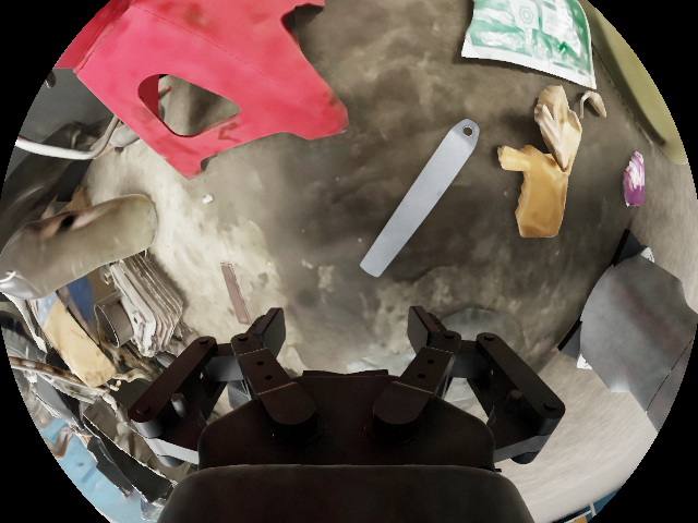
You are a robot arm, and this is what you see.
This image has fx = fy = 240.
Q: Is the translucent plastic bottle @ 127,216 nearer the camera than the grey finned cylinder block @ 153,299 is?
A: Yes.
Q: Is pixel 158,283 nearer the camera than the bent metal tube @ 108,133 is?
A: No.
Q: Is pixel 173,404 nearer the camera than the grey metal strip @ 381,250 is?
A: Yes.
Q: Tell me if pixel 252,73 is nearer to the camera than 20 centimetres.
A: Yes.
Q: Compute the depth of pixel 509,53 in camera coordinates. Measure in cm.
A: Approx. 11.5 centimetres.
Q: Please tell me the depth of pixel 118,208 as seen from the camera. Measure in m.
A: Approx. 0.201 metres.
